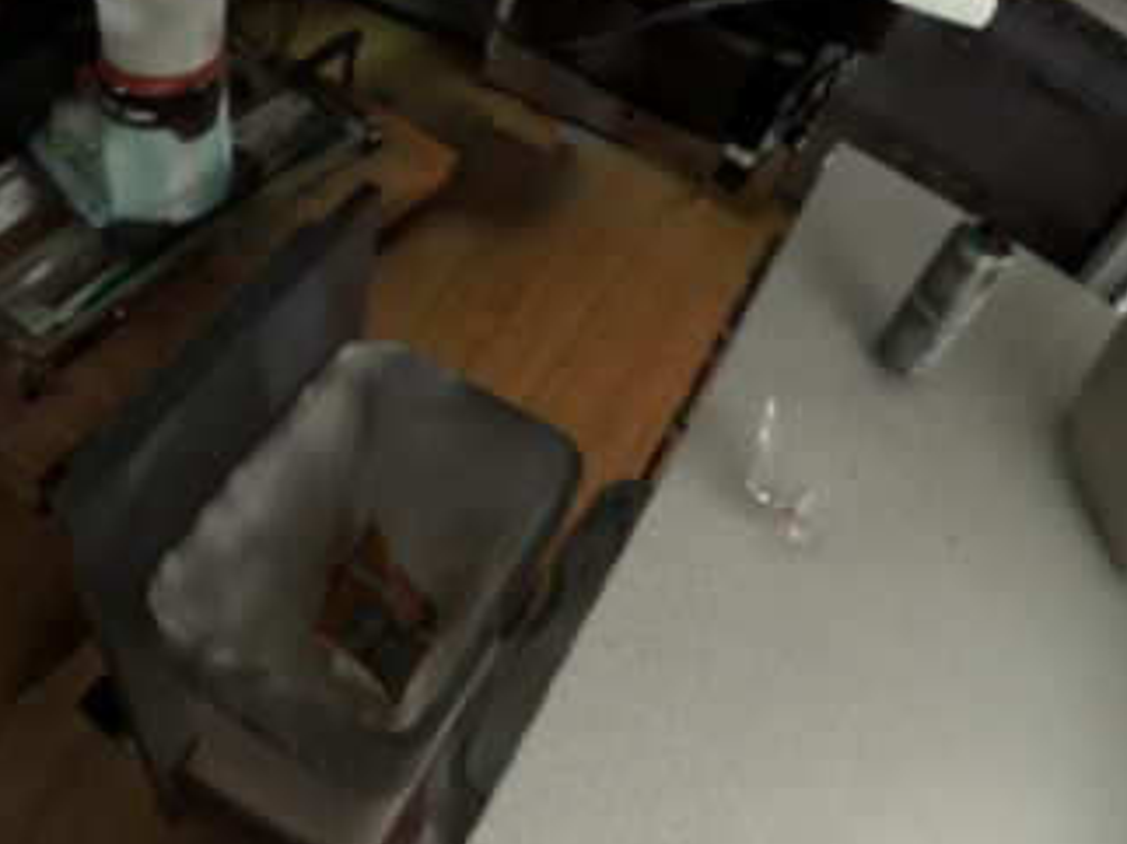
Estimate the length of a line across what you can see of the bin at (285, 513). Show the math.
True size ≈ 27.5 cm
Edge pixels: (209, 504), (482, 665)
Size in pixels = √((482 − 209)² + (665 − 504)²) = 317 px
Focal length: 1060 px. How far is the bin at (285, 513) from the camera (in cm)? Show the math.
Distance = focal length × true size ÷ size in pixels = 1060 × 27.5 ÷ 317 = 92.0 cm
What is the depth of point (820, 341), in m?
0.870
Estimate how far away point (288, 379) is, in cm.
92.7
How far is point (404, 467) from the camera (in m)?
1.124
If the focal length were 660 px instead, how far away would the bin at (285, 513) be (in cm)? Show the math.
Distance = focal length × true size ÷ size in pixels = 660 × 27.5 ÷ 317 = 57.3 cm
